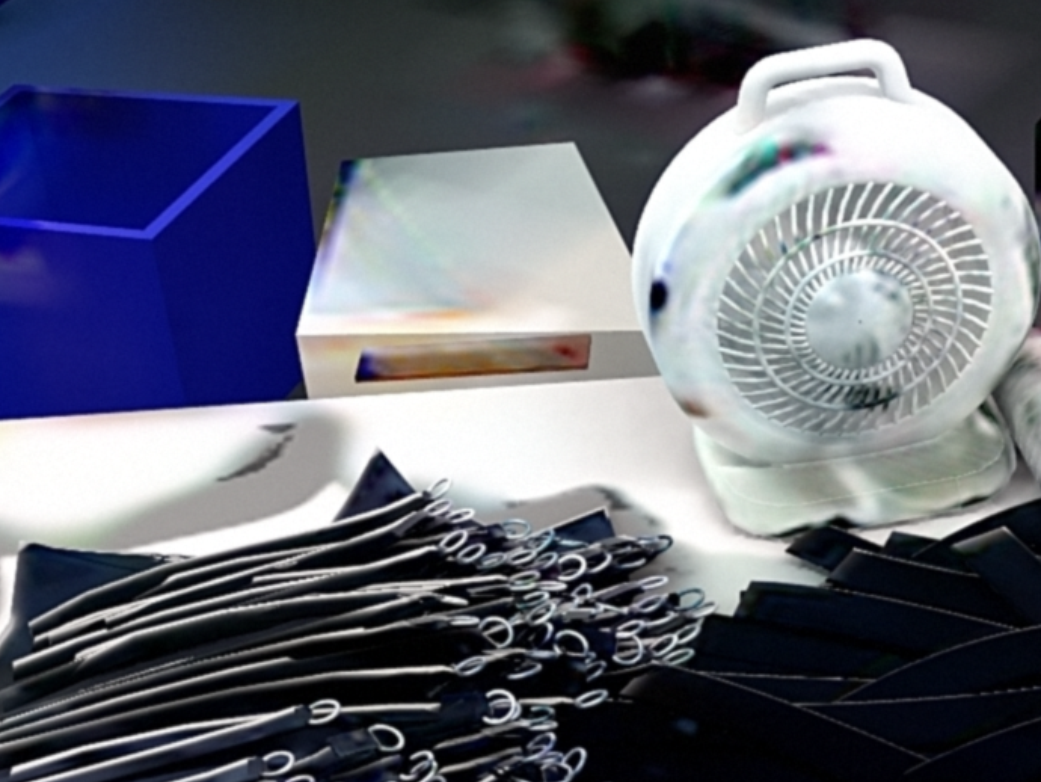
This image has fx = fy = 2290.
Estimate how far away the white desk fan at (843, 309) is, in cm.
147.7
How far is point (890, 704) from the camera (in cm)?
130.5
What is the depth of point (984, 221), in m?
1.44
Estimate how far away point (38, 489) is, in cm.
170.5
